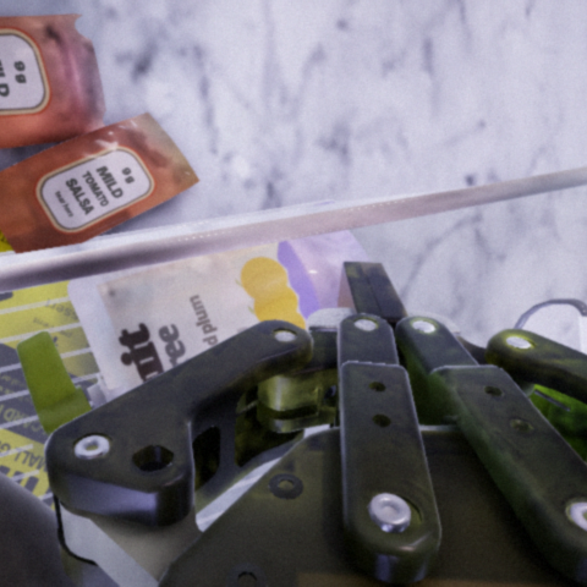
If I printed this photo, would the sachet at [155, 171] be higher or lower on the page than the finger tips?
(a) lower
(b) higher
(b) higher
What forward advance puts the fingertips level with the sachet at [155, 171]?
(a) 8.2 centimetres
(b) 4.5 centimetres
(b) 4.5 centimetres
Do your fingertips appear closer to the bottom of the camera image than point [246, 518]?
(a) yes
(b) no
(b) no
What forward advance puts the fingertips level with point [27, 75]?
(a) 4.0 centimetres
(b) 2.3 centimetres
(a) 4.0 centimetres
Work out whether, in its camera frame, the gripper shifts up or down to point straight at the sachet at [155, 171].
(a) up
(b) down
(a) up
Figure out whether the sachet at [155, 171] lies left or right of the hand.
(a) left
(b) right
(a) left
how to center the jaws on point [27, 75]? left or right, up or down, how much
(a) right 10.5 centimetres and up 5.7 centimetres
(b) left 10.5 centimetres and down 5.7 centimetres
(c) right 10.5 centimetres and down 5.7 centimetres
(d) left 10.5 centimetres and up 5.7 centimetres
(d) left 10.5 centimetres and up 5.7 centimetres
